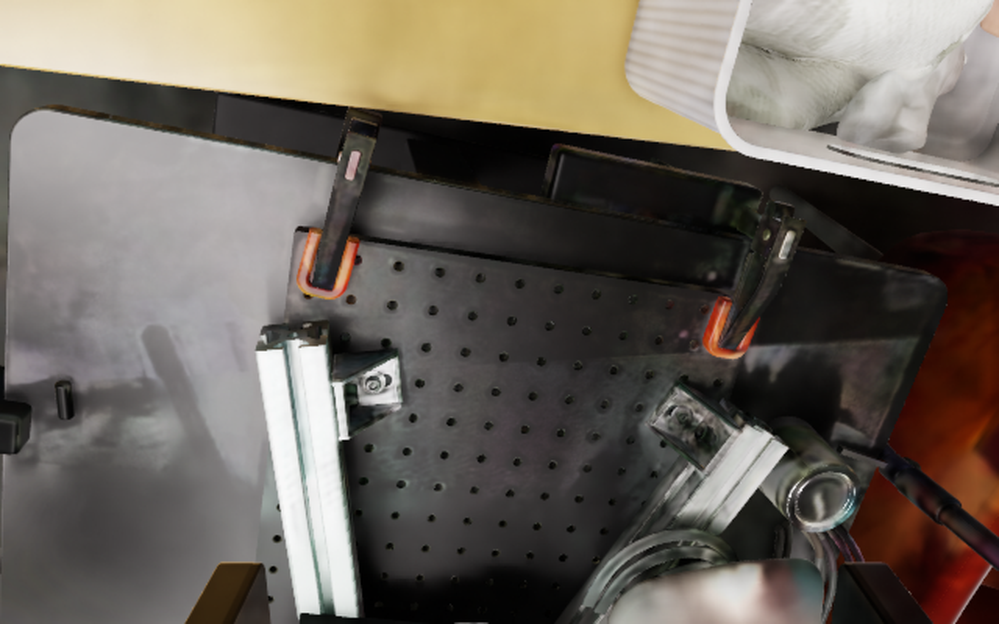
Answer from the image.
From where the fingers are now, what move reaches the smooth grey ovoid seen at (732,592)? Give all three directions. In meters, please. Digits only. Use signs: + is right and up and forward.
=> (0.143, -0.239, 0.321)
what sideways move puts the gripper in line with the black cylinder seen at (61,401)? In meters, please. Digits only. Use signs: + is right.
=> -0.273
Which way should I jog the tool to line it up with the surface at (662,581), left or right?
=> right
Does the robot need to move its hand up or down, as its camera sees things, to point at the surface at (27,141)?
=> up
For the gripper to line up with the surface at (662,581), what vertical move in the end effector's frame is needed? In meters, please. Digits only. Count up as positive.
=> -0.235
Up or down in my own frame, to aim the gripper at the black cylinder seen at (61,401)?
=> down
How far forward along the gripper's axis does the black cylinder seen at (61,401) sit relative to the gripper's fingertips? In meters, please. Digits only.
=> 0.327
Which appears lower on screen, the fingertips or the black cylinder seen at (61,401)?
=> the fingertips
